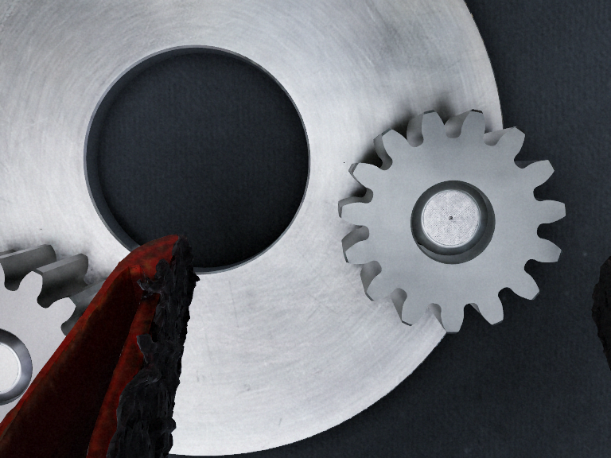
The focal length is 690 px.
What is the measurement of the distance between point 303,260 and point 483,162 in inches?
1.89

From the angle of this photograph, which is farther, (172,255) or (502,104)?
(502,104)

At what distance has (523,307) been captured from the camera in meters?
0.163

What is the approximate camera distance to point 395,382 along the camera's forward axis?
0.158 metres

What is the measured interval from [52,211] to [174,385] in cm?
8.5

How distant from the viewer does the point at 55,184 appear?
15.6 cm

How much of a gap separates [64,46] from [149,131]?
0.026 meters

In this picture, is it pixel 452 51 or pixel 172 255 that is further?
pixel 452 51

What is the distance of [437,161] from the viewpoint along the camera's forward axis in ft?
0.419

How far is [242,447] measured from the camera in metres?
0.160

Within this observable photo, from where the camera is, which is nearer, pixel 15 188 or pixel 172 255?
pixel 172 255

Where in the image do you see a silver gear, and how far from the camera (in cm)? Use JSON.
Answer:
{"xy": [386, 258], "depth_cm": 13.0}

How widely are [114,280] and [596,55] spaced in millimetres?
123

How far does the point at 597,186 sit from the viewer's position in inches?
6.30

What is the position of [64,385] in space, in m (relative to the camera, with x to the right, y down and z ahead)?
(-0.026, 0.017, 0.075)

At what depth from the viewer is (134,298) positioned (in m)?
0.093

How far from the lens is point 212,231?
0.539 feet

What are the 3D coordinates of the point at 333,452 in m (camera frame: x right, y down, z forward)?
(0.007, 0.054, 0.168)
